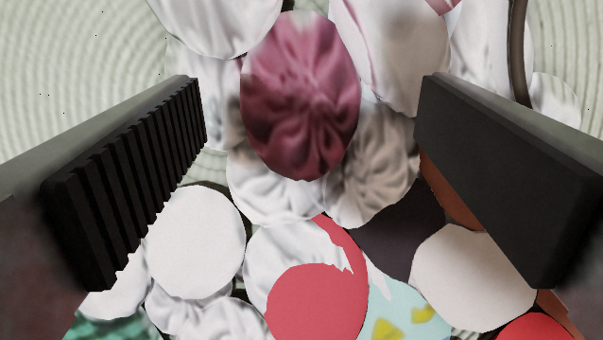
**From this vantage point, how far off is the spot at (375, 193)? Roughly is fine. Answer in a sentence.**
Relative to the camera, the spot at (375, 193) sits at a depth of 15 cm.

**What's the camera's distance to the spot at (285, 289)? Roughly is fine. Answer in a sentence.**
The z-distance from the camera to the spot at (285, 289) is 16 cm.

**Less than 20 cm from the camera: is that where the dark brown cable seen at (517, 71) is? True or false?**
True

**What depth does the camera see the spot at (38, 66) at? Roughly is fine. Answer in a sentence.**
The depth at the spot at (38, 66) is 16 cm.

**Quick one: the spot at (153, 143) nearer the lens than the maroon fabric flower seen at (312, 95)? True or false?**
True

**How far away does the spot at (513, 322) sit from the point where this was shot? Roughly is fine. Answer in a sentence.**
The depth of the spot at (513, 322) is 16 cm.

